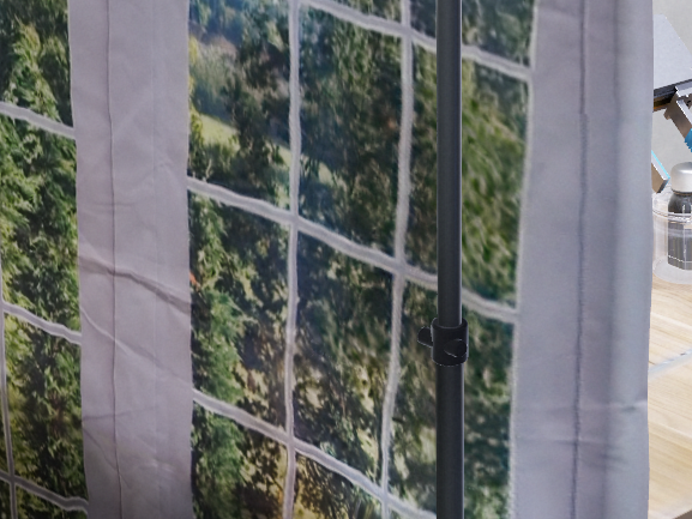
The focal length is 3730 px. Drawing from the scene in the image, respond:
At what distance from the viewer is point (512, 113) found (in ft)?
9.477

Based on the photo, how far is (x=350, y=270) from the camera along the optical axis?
3.071 metres

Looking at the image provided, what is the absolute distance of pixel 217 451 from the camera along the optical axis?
128.89 inches

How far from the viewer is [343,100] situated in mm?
3024

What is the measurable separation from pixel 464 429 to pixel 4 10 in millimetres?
627

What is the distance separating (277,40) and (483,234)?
0.264 metres

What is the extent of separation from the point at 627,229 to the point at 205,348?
1.677ft

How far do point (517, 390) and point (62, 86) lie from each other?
0.569 metres

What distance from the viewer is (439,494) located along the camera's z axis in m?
2.946

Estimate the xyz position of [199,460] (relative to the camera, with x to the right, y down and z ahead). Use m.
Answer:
(-0.129, 0.178, 3.297)

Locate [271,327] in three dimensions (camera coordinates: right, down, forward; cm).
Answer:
(-6.3, 5.8, 317.4)

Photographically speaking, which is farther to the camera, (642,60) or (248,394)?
(248,394)

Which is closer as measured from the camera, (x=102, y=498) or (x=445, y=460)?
(x=445, y=460)

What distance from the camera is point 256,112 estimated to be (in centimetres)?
311.4

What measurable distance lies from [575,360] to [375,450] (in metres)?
0.232

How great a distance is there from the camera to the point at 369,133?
9.881 feet

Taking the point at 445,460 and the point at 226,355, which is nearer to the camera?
the point at 445,460

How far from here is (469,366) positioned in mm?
2979

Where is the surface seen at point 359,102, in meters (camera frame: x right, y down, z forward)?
(0.011, -0.127, 3.009)

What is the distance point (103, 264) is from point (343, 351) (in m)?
0.318

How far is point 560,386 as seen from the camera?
295.4 cm
